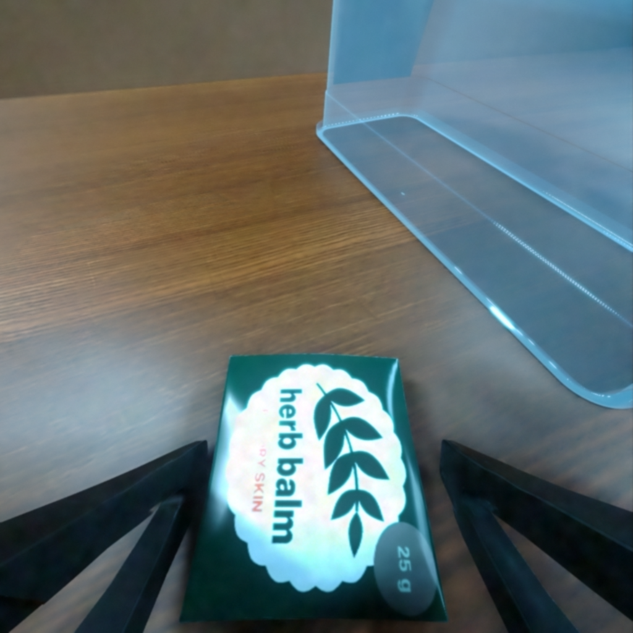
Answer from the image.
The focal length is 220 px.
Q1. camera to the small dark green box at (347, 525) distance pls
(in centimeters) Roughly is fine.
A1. 6

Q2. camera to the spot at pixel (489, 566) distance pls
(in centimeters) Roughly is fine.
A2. 6

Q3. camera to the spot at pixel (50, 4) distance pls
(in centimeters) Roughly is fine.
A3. 24

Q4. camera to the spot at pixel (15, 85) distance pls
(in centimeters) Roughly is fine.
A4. 27

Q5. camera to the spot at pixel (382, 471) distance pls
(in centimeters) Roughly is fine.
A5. 6

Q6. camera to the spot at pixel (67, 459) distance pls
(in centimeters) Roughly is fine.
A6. 9

